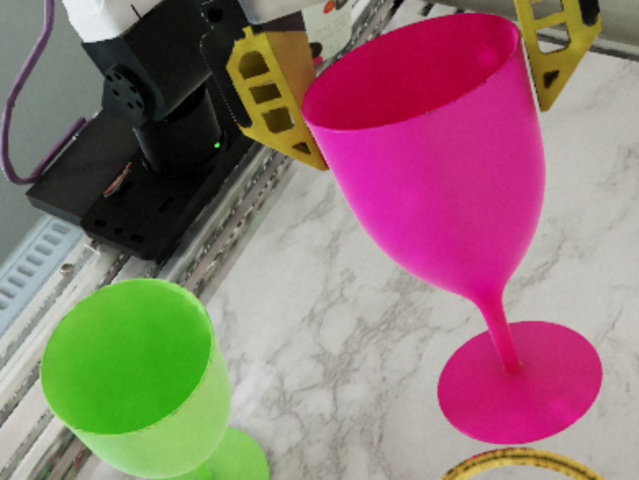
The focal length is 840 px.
**I wonder if the point at <444, 316> is further away from the camera than the green wine glass near <163, 369>. Reply YES or NO.**
YES

**How far is the green wine glass near <163, 369> located from the point at <161, 58> (inches)? Reply in plain English.**
A string stretched from the green wine glass near <163, 369> to the point at <161, 58> would measure 8.0 inches.

**please estimate depth for the point at <346, 161>
In inches, please. Reply in plain English.**
The point at <346, 161> has a depth from the camera of 11.7 inches.

**camera to the pink wine glass near <448, 167> distance pls
In inches, please. Reply in plain English.**
The distance between the lens and the pink wine glass near <448, 167> is 11.3 inches.

**Can you tell how far the point at <446, 77> is from the camera (inches)? Reply in plain English.**
From where the picture was taken, the point at <446, 77> is about 13.8 inches away.

**How much farther from the camera is the point at <605, 351> than the point at <453, 38> (inches)? Reply in plain English.**
Along the optical axis, the point at <605, 351> is offset behind the point at <453, 38> by 7.9 inches.

**Depth to the point at <230, 367>, please. In inches, please. Reply in plain English.**
The range from the camera to the point at <230, 367> is 22.3 inches.

**How far away from the viewer does the point at <161, 58> sit (inches)? Reply in plain English.**
The range from the camera to the point at <161, 58> is 21.0 inches.

